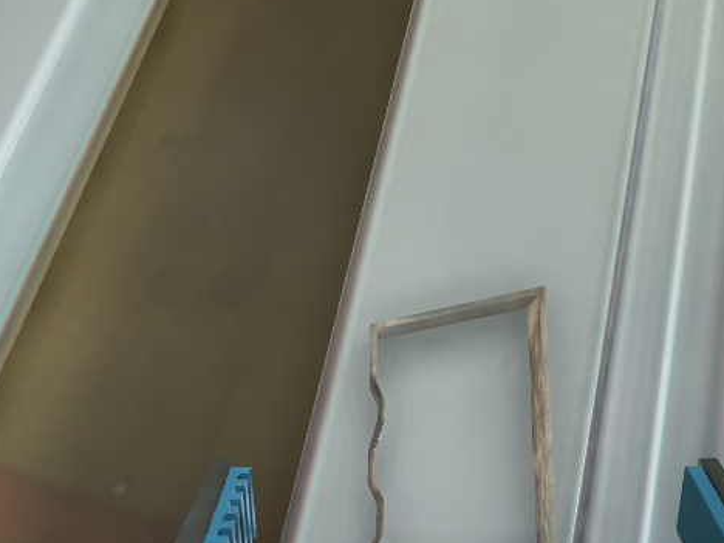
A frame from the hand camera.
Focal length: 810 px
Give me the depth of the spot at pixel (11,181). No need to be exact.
24 centimetres

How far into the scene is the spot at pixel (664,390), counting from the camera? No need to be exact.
20 centimetres

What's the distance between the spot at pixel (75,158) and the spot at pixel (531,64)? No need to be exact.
15 centimetres

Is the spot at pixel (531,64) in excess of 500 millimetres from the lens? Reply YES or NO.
NO

